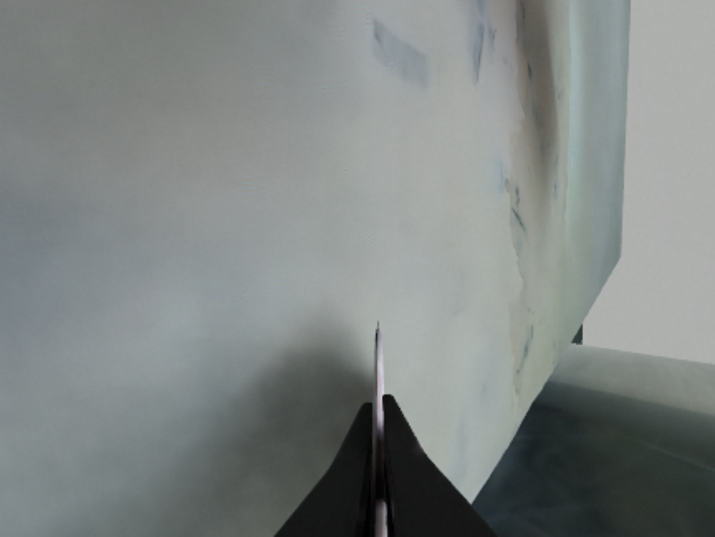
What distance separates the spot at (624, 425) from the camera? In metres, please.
0.432 metres.
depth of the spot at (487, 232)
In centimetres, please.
24.5 centimetres.
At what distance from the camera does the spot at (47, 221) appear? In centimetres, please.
7.6 centimetres.
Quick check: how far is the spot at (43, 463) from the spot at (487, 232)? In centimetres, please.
25.0 centimetres.
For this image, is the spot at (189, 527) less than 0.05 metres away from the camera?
No.
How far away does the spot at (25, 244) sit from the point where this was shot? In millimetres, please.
74 millimetres.
